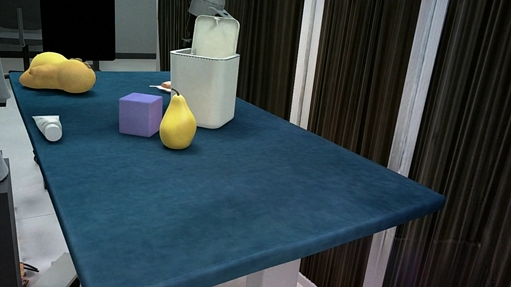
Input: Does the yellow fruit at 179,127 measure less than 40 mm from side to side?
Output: no
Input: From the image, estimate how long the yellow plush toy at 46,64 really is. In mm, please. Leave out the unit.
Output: 184
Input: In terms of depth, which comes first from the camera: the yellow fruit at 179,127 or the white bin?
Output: yellow fruit
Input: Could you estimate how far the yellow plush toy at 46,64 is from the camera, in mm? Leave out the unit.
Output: 1131
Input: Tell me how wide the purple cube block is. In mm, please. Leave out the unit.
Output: 95
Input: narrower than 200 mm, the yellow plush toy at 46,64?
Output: yes
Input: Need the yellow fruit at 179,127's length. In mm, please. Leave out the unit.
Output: 96
